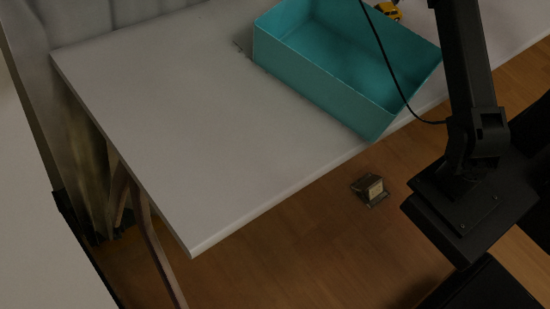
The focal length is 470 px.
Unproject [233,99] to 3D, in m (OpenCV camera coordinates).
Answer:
(-0.083, -0.108, 0.933)

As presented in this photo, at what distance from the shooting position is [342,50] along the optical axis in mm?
1079

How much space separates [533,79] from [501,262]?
1.119 m

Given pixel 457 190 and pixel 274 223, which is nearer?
pixel 457 190

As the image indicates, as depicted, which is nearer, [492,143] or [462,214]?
[492,143]

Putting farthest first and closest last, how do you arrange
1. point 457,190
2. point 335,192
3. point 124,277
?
point 335,192, point 124,277, point 457,190

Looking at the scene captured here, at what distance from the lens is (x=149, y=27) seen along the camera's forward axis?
1002mm

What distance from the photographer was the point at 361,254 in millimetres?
1618

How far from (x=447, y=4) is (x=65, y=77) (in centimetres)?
68.7

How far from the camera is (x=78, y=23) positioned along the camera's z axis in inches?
35.61

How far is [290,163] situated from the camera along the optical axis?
2.864 feet

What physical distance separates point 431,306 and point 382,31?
2.537ft

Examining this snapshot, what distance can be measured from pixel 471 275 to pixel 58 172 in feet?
4.071

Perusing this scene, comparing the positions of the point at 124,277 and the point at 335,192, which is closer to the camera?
the point at 124,277

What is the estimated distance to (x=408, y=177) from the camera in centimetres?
185.2

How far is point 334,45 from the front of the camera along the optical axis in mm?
1082

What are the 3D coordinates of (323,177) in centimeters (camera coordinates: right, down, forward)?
(18.3, 8.6, 177.2)

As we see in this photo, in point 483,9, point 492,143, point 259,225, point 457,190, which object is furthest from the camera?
point 259,225

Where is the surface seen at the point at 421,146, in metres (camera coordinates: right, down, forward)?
(0.611, -0.034, 1.959)

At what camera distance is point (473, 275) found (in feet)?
4.551

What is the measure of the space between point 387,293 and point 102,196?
95.1cm

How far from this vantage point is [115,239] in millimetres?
1448

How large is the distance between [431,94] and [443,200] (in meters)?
0.372
